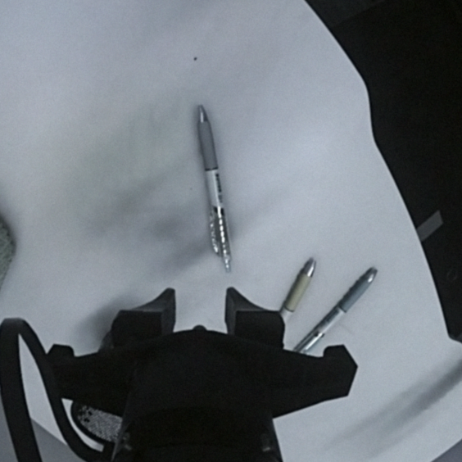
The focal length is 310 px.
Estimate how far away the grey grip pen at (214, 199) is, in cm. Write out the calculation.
Physical span ≈ 15.0 cm
Edge pixels: (199, 104), (226, 273)
Span in the image = √((226 - 199)² + (273 - 104)²) = 171 px
Depth = focal length · physical span / span in the image = 310 · 15.0 / 171 = 27.2 cm
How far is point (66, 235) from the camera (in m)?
0.278
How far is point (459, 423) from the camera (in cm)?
39.4
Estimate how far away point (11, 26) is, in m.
0.218
